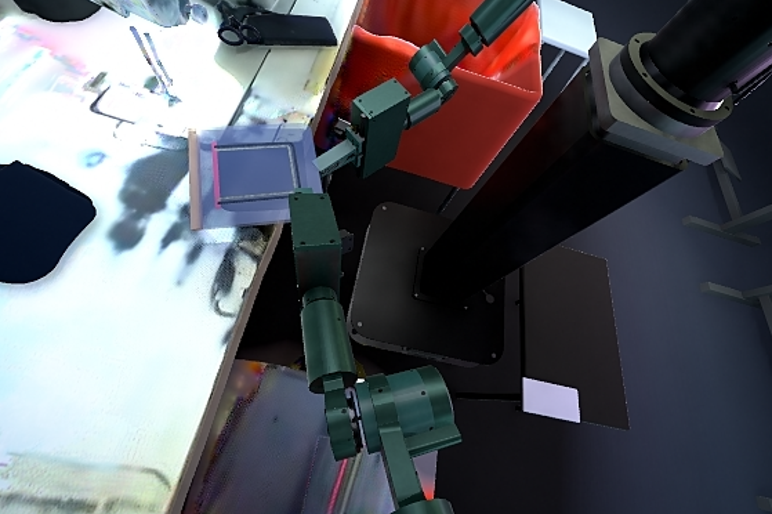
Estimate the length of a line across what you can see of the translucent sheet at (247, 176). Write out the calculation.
Physical span ≈ 19.2 cm
Edge pixels: (189, 179), (318, 173)
Span in pixels = √((318 - 189)² + (179 - 173)²) = 129 px
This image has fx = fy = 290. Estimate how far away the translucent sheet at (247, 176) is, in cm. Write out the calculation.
Depth = focal length × physical span / span in pixels = 290 × 19.2 / 129 = 43.2 cm
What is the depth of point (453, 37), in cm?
100.3
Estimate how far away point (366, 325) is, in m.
0.827
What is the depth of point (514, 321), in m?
1.373
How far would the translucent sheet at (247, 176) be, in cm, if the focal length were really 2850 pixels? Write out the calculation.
Depth = focal length × physical span / span in pixels = 2850 × 19.2 / 129 = 424.2 cm
